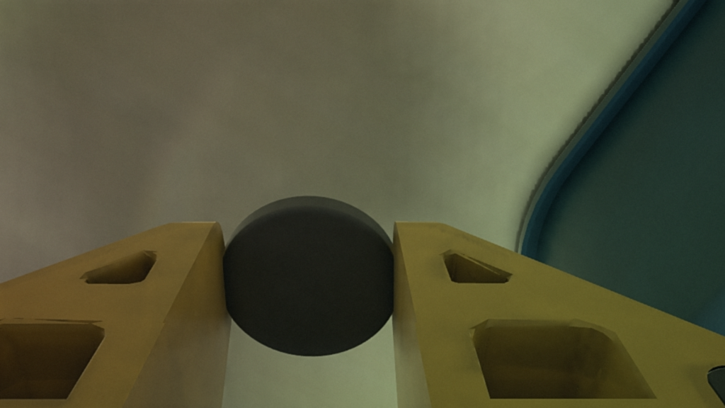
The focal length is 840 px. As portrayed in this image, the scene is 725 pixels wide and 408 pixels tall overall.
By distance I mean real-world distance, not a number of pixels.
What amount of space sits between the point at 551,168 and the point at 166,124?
0.291ft

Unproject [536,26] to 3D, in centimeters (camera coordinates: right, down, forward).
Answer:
(3.7, -3.8, 18.1)

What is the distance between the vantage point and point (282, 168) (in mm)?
196

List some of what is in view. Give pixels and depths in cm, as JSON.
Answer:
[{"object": "dark round disc", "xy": [325, 256], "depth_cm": 8.7}]

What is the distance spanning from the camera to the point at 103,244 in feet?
0.68

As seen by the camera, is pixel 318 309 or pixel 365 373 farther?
pixel 365 373

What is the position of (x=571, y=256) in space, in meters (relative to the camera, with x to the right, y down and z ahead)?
(0.045, 0.011, 0.182)

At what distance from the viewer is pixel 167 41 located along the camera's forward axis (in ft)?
0.59

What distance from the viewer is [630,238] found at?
162 millimetres

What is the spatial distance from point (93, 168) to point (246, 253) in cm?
12.1

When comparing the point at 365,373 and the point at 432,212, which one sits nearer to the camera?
the point at 432,212

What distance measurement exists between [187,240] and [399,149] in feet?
0.39

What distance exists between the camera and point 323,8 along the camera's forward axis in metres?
0.18

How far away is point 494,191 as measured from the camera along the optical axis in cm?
20.0

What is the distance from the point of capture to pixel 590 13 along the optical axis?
0.18 metres

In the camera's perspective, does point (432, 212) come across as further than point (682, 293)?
Yes

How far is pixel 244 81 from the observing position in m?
0.19

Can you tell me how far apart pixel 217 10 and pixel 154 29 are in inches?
0.56
